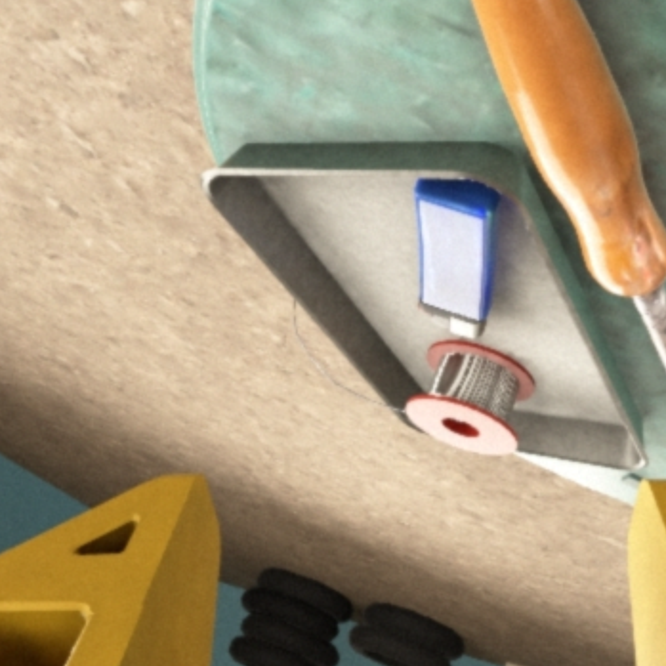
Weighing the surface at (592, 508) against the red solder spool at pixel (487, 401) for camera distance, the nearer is the red solder spool at pixel (487, 401).
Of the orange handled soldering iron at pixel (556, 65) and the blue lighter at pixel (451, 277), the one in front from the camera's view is the orange handled soldering iron.
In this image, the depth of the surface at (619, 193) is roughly 21.4 cm.
